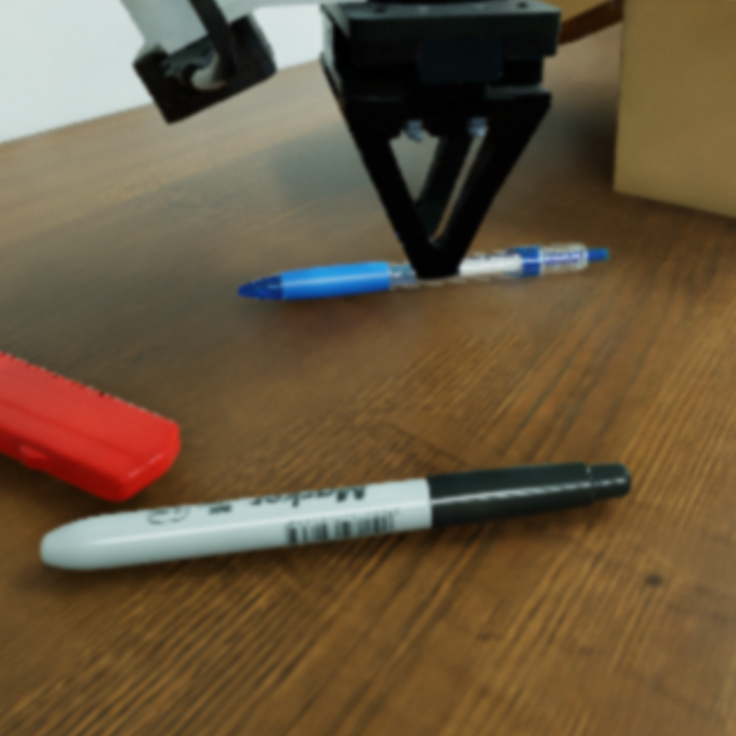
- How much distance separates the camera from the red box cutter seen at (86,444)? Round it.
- 23 centimeters.
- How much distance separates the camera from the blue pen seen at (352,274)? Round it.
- 31 centimeters.
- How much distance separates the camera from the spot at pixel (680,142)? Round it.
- 37 centimeters.
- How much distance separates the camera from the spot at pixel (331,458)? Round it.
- 24 centimeters.
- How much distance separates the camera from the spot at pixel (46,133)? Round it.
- 52 centimeters.
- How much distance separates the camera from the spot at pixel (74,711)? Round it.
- 18 centimeters.
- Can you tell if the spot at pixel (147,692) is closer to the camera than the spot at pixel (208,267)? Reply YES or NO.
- YES.
